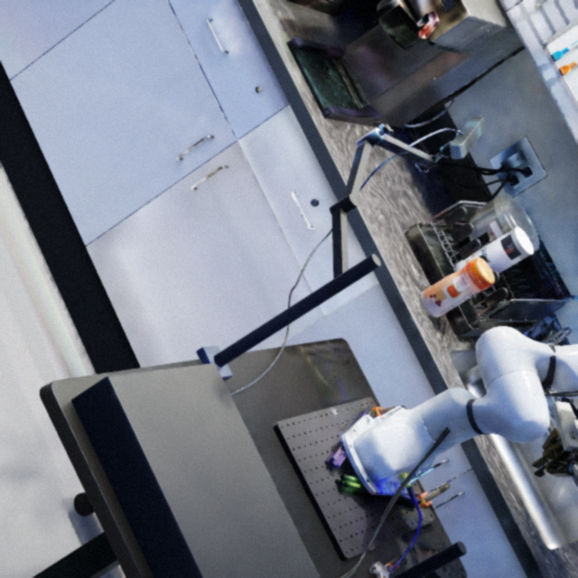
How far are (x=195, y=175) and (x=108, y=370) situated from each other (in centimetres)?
55.8

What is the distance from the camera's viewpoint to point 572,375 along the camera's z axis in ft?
12.091

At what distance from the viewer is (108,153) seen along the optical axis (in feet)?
15.286

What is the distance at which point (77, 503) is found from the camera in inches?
169.39

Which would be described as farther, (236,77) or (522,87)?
(522,87)

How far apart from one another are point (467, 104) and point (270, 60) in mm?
676

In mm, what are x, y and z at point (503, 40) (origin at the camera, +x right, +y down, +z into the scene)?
(531, -616, 4505)

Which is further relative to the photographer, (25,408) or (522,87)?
(522,87)

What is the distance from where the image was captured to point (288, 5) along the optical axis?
462.1 cm

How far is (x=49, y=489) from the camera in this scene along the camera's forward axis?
427.4 centimetres

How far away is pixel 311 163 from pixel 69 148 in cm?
71.1

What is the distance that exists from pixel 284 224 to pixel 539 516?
98.3 cm

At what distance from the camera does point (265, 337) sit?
3501mm

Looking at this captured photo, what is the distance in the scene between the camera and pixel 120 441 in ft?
10.085

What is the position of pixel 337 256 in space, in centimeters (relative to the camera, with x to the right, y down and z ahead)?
(9.2, -6.1, 347.3)

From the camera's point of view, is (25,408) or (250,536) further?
(25,408)

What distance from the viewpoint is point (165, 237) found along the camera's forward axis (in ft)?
15.008
